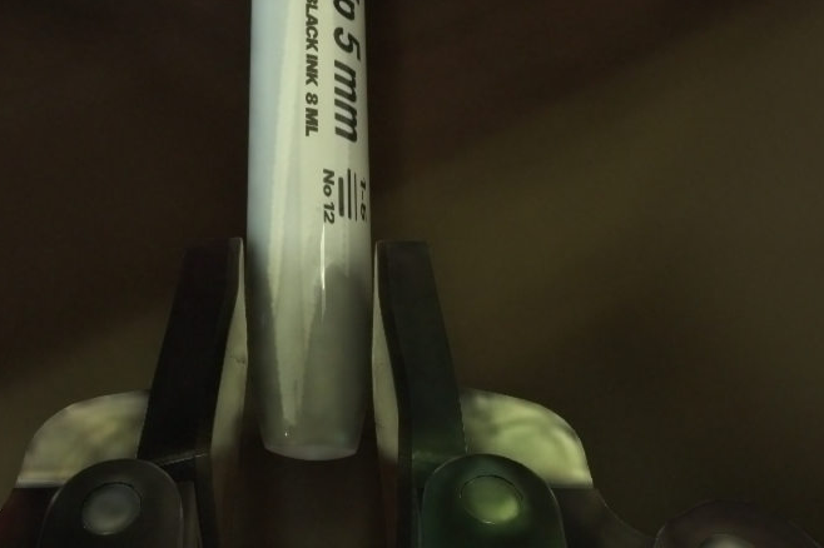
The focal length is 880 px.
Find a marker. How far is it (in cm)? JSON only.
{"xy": [299, 214], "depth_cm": 11.7}
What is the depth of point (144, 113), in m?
0.177
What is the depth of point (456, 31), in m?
0.186
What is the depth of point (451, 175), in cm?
16.7
